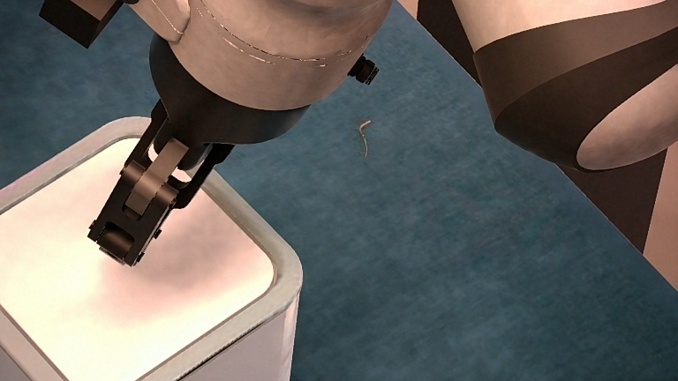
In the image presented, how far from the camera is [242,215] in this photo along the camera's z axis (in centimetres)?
118.8

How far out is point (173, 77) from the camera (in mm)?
1032

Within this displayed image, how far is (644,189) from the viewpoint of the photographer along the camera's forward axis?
1.873m

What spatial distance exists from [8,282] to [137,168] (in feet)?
0.473

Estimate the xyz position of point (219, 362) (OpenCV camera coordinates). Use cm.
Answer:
(-5.6, 8.1, 115.2)

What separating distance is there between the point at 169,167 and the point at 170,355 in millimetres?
122

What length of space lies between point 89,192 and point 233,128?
17.6 centimetres

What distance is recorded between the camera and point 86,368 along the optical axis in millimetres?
1135

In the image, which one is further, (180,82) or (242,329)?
(242,329)

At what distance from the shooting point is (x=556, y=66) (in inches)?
35.77

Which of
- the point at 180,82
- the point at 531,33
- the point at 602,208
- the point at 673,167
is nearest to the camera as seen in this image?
the point at 531,33

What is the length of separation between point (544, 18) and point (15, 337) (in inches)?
13.73

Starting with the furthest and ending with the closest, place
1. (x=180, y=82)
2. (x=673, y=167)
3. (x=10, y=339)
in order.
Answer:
1. (x=673, y=167)
2. (x=10, y=339)
3. (x=180, y=82)

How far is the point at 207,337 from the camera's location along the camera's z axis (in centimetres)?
114.6

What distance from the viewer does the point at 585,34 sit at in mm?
906

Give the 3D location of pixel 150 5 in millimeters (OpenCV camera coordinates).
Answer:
(-77, -75, 997)

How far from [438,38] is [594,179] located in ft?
0.533

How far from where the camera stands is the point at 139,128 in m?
1.217

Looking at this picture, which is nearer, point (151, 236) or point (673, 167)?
point (151, 236)

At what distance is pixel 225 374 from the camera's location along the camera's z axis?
1.165 m

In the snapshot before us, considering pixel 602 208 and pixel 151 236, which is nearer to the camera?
pixel 151 236

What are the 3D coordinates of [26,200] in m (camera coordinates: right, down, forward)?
(-0.152, 0.005, 1.189)

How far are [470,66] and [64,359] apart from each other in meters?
0.652
